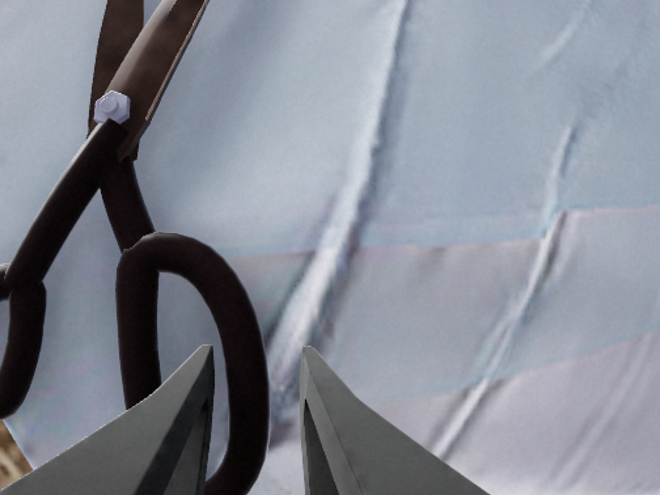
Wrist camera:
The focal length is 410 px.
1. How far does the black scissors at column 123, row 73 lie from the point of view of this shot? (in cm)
11.7cm
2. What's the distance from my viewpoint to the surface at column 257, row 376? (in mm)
109mm
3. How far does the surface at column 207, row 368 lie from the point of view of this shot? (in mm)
95mm
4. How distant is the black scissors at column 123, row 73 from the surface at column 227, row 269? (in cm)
7.6cm
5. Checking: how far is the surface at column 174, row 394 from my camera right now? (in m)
0.072m
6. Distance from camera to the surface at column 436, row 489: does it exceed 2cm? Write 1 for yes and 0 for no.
1
